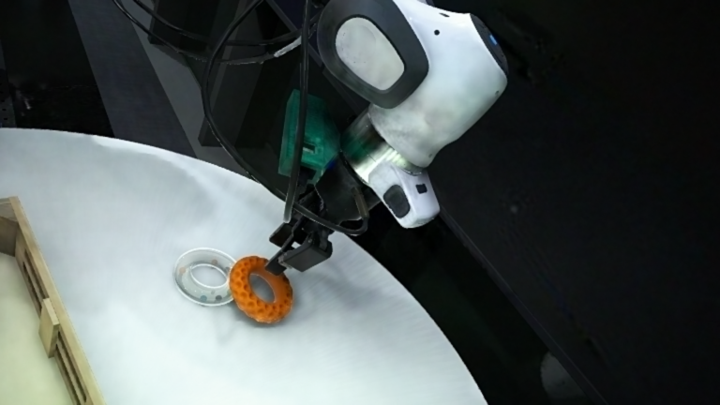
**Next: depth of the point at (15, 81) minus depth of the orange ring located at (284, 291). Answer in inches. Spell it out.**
Eleven inches.

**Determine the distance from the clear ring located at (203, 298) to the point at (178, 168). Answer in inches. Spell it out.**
Ten inches.

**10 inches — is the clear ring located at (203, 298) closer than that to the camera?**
No.

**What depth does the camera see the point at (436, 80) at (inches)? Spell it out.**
Nineteen inches.

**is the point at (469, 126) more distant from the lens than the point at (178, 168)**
No.

